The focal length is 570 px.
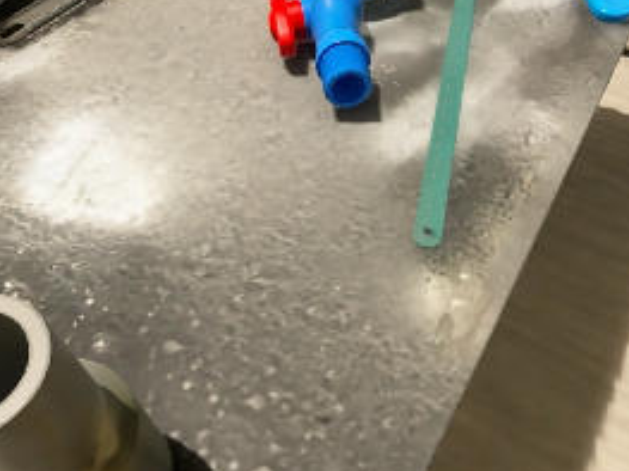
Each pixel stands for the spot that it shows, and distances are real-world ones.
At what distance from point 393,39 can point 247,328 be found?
0.575ft

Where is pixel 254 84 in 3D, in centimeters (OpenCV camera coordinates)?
(-2.8, -7.0, 27.9)

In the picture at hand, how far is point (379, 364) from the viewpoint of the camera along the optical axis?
0.633 ft

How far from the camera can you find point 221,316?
0.667 ft

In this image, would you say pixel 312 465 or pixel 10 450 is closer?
pixel 10 450

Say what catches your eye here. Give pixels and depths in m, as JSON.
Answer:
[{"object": "green strip", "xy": [448, 139], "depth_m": 0.255}, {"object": "blue elbow tap", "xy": [319, 22], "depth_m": 0.272}, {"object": "gray pipe coupling", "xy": [44, 441], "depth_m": 0.106}]

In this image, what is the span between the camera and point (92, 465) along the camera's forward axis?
12.5 centimetres

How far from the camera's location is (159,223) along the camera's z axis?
0.229m

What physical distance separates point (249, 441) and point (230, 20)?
22.1 centimetres

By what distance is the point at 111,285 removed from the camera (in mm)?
211

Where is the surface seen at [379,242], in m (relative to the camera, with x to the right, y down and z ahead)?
(0.025, 0.003, 0.224)

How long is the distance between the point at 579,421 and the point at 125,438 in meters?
0.432

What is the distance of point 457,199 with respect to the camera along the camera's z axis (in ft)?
0.778

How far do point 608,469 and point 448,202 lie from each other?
0.331 metres

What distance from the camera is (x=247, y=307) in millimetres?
206

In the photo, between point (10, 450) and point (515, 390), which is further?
point (515, 390)

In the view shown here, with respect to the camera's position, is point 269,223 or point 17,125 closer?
point 269,223

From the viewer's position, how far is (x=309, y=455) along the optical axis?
17.4cm
